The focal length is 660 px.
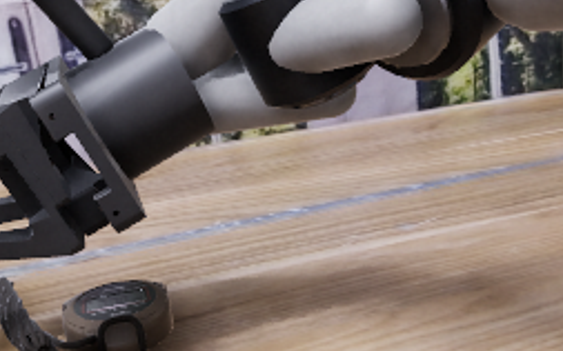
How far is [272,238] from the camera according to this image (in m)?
0.470

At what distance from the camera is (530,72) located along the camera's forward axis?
0.888m

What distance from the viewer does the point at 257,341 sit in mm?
340

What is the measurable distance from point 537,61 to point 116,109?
748mm

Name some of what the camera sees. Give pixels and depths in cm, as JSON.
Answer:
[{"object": "handheld digital stopwatch", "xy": [136, 294], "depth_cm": 36.0}]

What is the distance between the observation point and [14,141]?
0.812 ft

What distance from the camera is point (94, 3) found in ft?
2.207

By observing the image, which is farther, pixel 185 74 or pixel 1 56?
pixel 1 56

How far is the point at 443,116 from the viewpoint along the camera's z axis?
0.793 meters

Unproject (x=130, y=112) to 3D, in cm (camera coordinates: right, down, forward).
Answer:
(-6.3, -2.6, 27.1)

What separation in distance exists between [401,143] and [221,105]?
0.431m

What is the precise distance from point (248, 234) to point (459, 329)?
0.188 meters

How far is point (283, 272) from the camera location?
0.417 meters

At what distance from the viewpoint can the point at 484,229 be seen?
1.505ft

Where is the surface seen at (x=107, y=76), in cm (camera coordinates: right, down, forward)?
(-7.3, -4.1, 27.2)

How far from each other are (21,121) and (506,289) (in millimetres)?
274
